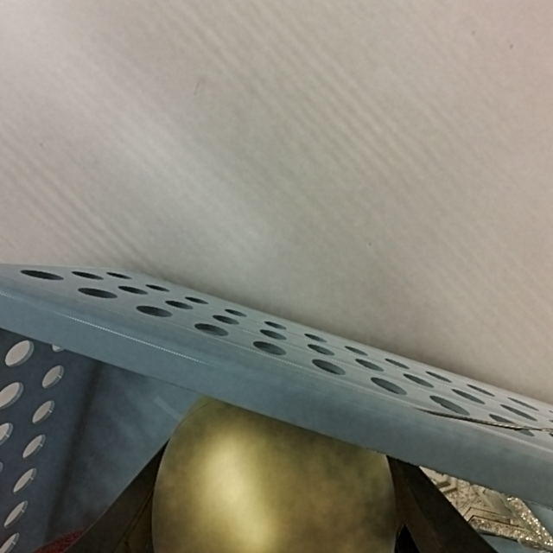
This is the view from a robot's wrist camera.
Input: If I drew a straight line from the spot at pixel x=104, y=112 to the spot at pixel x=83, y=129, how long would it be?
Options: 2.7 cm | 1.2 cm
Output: 1.2 cm
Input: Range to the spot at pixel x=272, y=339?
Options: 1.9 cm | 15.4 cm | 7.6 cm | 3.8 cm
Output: 7.6 cm
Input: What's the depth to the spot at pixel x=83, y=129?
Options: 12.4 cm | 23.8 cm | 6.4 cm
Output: 12.4 cm
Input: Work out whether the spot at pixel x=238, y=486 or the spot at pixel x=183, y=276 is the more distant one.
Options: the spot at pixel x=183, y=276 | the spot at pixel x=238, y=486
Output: the spot at pixel x=183, y=276
